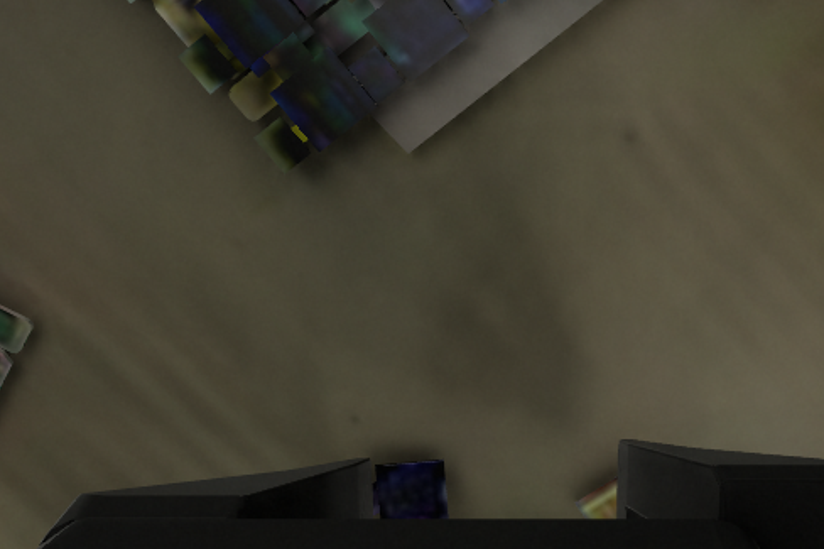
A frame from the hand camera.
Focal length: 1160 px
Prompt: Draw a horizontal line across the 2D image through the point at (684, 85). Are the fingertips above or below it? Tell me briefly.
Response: In the 2D image, the fingertips are below the point at (684, 85).

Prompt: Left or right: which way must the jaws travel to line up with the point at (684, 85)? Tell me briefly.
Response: Right, as far as I can tell.

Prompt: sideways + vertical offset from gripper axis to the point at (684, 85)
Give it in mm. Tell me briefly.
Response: Shift 31 mm right and 65 mm up.

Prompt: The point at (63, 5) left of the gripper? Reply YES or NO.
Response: YES

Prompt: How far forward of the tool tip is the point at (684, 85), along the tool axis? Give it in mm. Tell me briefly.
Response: Looks like 16 mm.

